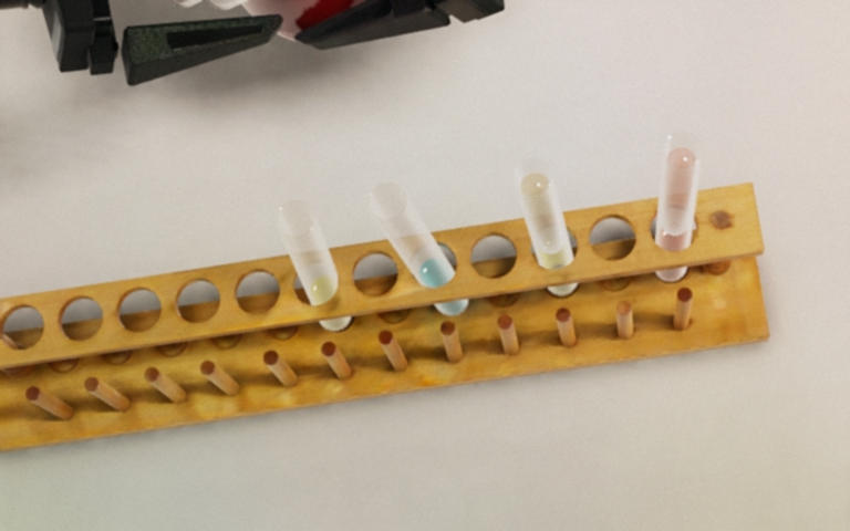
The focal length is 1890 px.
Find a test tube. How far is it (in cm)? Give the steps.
Position in the image: (683, 177)
Endpoints: (659, 189), (697, 192)
Span in the image = √((697 - 659)² + (192 - 189)²) = 38 px
True span ≈ 1.7 cm
Depth = focal length × true span / span in the image = 1890 × 1.7 / 38 = 84.6 cm
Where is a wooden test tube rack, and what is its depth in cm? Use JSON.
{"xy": [229, 354], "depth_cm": 98.7}
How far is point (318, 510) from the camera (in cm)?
97.8
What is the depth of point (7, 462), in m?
0.999
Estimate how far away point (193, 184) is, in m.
1.024
